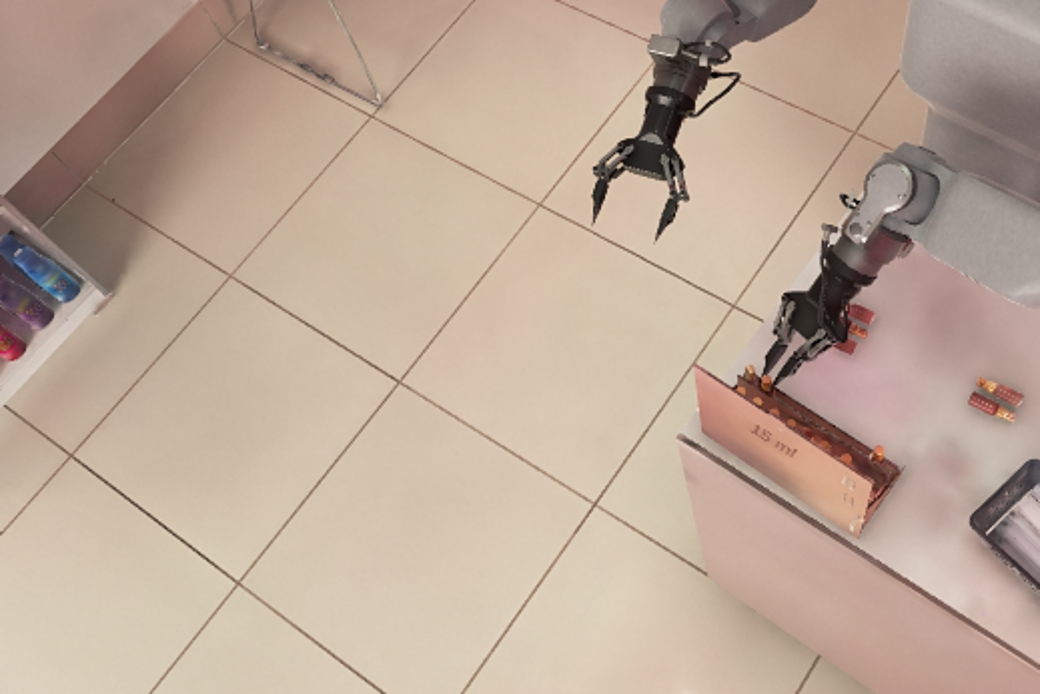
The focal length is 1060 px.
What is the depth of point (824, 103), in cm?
255.3
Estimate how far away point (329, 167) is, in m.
2.641
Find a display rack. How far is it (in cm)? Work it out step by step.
Position in the image: (804, 472)
Edge pixels: (695, 380), (881, 502)
Span in the image = √((881 - 695)² + (502 - 380)²) = 222 px
Actual span ≈ 27.5 cm
Distance from the camera = focal length × actual span / span in the image = 1060 × 27.5 / 222 = 131.3 cm
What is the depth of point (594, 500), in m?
2.202
